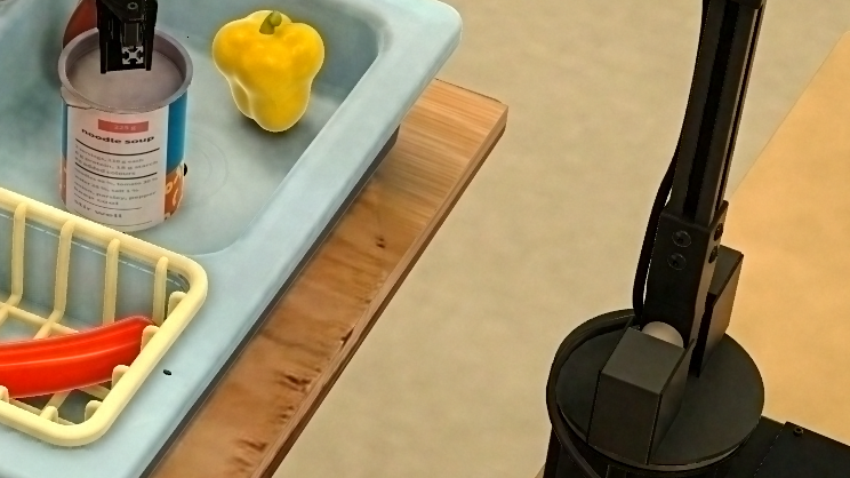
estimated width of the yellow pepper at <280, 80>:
0.05 m.
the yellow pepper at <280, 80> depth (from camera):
1.91 m.
